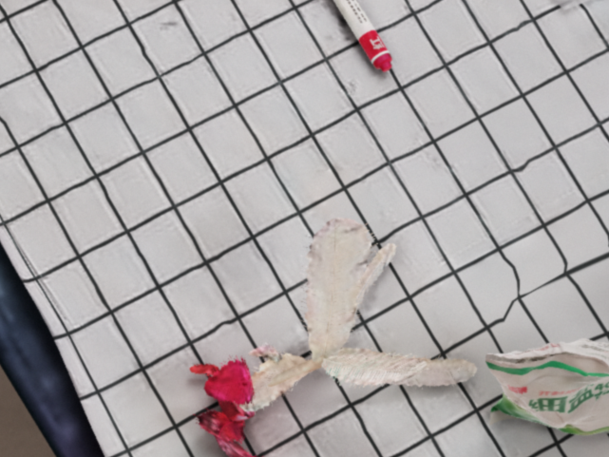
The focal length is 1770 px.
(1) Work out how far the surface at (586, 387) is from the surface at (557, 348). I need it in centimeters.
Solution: approx. 6.0 centimeters
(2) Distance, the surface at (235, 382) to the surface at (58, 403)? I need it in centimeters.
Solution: approx. 14.6 centimeters
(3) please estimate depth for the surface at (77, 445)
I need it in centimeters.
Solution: approx. 125.9 centimeters
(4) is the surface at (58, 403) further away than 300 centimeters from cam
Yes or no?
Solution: no
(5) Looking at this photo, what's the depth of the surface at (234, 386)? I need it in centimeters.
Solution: approx. 119.9 centimeters
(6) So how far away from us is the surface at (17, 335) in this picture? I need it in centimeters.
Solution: approx. 128.1 centimeters
